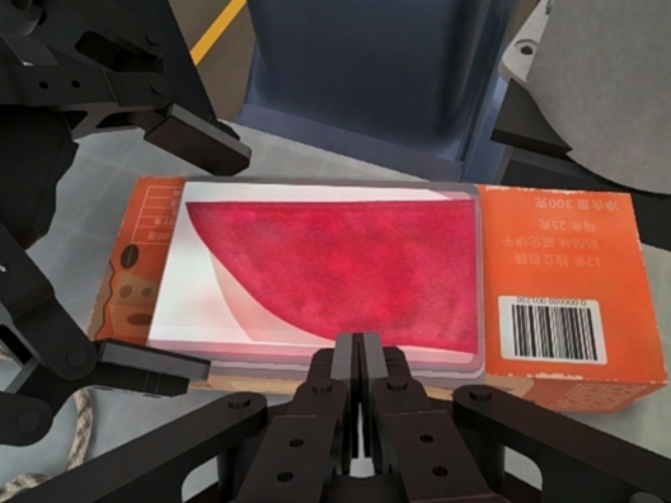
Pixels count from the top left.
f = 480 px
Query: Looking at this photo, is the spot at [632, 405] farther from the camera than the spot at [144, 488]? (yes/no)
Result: yes
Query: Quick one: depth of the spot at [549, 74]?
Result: around 27.3 centimeters
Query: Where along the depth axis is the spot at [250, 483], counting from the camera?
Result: around 7.2 centimeters
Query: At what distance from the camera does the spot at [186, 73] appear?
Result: around 55.2 centimeters
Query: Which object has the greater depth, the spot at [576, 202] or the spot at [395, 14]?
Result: the spot at [395, 14]
